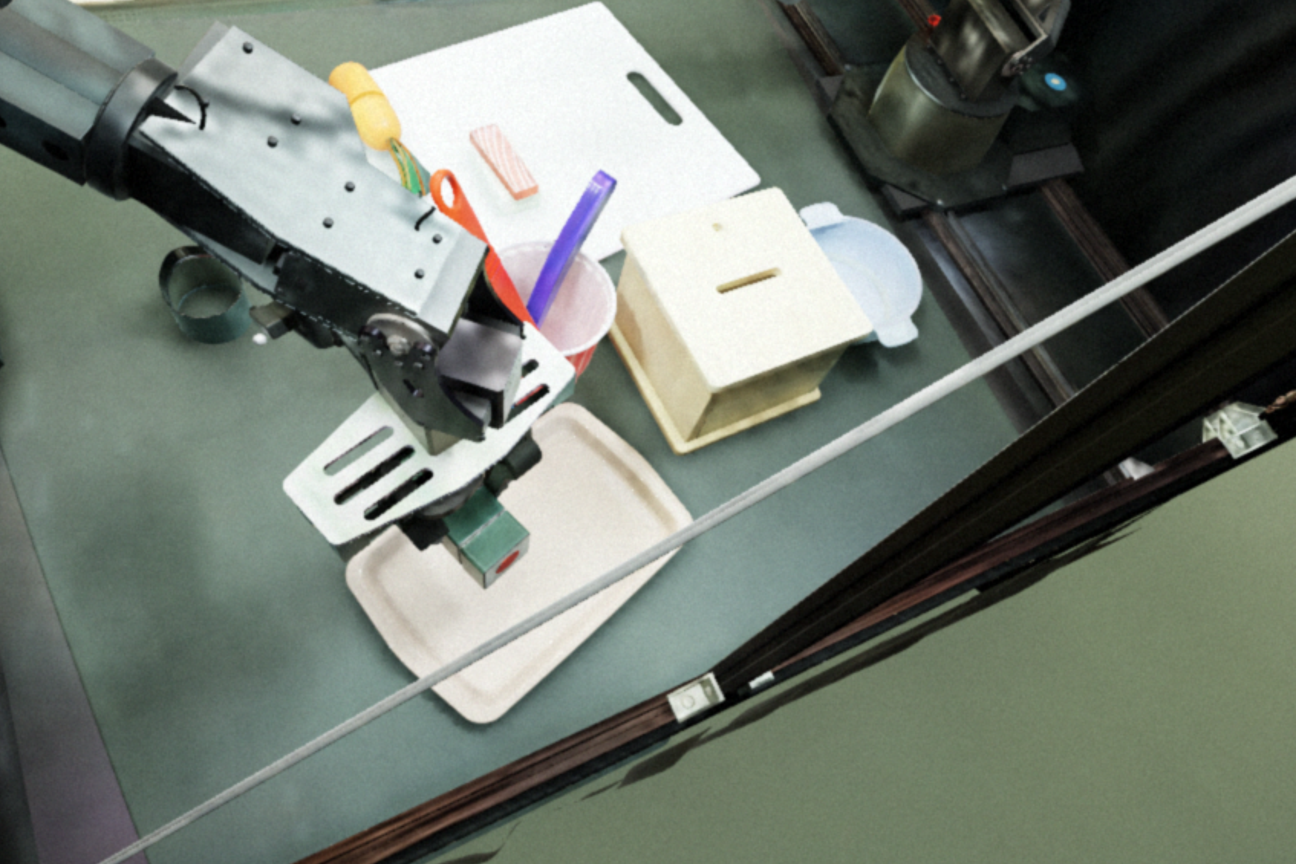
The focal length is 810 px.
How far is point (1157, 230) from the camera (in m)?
0.822
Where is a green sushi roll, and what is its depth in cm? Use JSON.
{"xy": [490, 548], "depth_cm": 47.6}
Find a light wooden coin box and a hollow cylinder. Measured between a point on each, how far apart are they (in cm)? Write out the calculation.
Light wooden coin box: pixel (716, 302), depth ~ 59.2 cm
Hollow cylinder: pixel (181, 277), depth ~ 60.1 cm
Gap in the image plane ~ 39.9 cm
Depth gap = 60.1 - 59.2 = 0.9 cm
Distance = sqrt(gap in the image plane**2 + depth gap**2) = sqrt(39.9**2 + 0.9**2) = 39.9 cm
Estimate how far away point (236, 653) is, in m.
0.521
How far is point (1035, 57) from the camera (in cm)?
73.7
